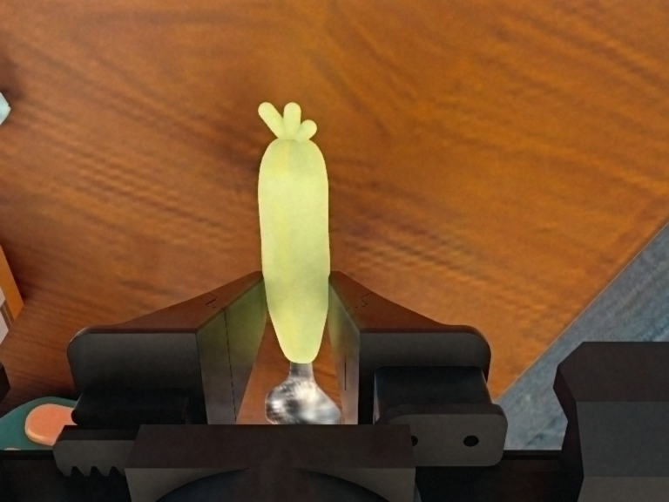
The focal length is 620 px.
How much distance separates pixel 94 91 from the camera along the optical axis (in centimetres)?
20.5

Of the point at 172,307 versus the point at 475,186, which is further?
the point at 475,186

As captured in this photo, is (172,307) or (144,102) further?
(144,102)

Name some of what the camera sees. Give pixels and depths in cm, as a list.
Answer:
- yellow-green handled scoop (299, 322): 20.3 cm

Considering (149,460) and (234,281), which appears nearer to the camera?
(149,460)

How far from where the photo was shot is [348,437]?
0.354 ft

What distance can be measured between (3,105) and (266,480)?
0.161m

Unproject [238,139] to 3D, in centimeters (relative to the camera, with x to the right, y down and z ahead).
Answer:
(-3.4, -3.9, 21.6)

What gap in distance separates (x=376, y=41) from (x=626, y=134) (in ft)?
0.306

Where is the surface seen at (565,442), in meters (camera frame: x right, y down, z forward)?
(0.044, 0.036, 0.117)

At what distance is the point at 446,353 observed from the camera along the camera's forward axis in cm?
13.5

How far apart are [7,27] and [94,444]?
0.459 feet

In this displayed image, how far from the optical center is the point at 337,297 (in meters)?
0.168

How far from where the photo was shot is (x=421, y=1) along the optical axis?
0.612ft

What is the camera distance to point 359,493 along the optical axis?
10.2 centimetres

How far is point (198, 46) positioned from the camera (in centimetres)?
19.6

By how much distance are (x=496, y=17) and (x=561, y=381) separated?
0.392 ft

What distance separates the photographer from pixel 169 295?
26.1 cm
